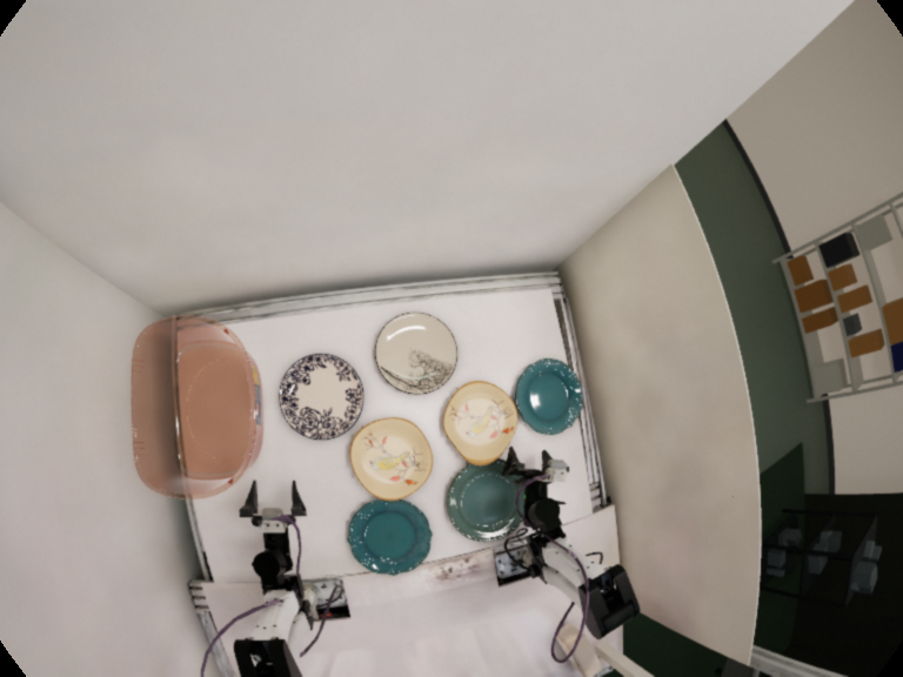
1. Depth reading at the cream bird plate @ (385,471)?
About 88.1 cm.
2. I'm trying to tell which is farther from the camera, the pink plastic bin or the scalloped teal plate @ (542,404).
The scalloped teal plate.
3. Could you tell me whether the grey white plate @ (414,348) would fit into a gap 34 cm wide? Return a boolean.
True
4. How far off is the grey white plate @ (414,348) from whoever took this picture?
About 97.5 cm.
